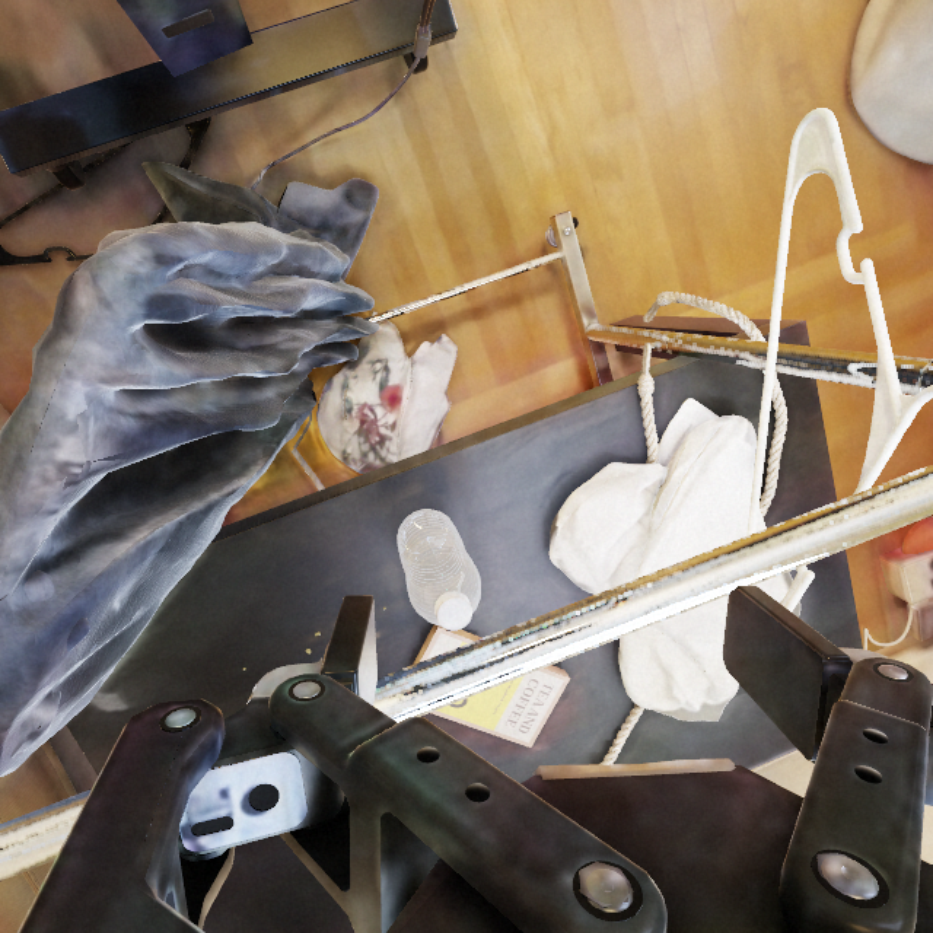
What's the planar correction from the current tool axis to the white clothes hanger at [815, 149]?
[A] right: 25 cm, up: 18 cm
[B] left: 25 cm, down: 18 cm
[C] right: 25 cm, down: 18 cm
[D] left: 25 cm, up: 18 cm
[A]

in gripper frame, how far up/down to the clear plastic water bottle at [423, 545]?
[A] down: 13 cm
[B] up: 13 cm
[A]

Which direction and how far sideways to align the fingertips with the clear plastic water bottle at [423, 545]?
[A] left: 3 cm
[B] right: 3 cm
[A]

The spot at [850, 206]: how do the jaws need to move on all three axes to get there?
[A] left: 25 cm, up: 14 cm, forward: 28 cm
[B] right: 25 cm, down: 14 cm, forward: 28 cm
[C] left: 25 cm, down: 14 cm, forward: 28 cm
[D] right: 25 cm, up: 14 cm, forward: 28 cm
[D]

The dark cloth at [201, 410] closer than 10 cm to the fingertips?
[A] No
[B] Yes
[A]

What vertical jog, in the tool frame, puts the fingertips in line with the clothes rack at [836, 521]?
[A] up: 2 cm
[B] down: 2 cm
[B]

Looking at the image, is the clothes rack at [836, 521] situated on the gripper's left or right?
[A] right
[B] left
[A]

